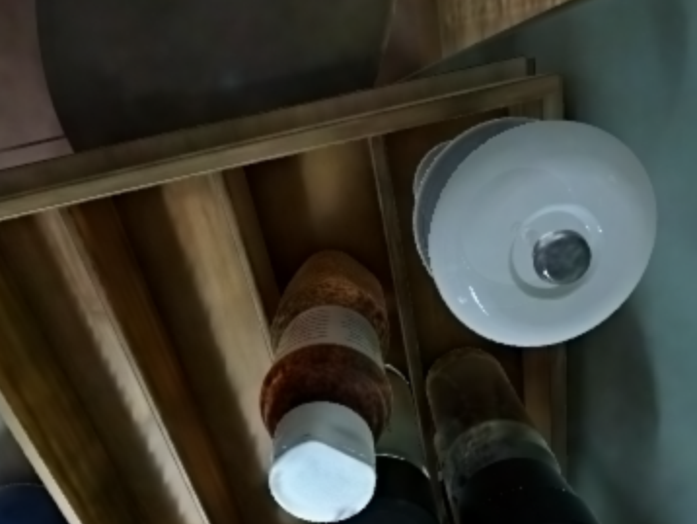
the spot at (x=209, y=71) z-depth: 20.5 inches
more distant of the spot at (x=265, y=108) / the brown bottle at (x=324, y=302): the spot at (x=265, y=108)
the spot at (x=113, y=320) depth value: 8.7 inches
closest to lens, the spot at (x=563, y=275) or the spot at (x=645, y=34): the spot at (x=563, y=275)
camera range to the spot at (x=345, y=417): 5.0 inches
